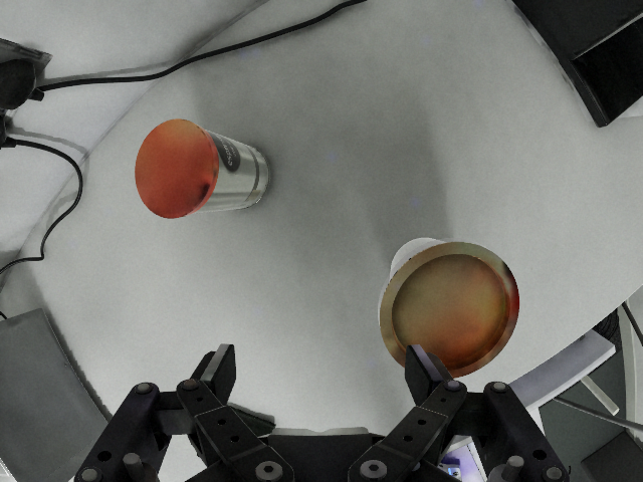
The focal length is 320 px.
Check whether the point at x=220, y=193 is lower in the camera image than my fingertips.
No.

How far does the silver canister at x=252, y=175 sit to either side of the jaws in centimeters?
6.5 centimeters to the left or so.

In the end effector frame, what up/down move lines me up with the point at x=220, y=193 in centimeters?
Target offset 8.5 centimeters up.

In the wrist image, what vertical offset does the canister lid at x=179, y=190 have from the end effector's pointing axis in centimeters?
Roughly 8.8 centimeters up.

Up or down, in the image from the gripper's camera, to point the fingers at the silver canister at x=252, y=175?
Up, in its own frame.

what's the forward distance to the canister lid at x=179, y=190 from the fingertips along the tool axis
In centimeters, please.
The canister lid at x=179, y=190: 6.6 centimeters.

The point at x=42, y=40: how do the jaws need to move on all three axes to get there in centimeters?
25.8 centimeters to the left, 24.2 centimeters up and 4.0 centimeters forward, relative to the hand.

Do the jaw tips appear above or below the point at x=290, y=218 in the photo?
In the photo, the jaw tips are below the point at x=290, y=218.

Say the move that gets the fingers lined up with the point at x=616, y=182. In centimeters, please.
Shift it 37.0 centimeters to the right and 11.7 centimeters up.

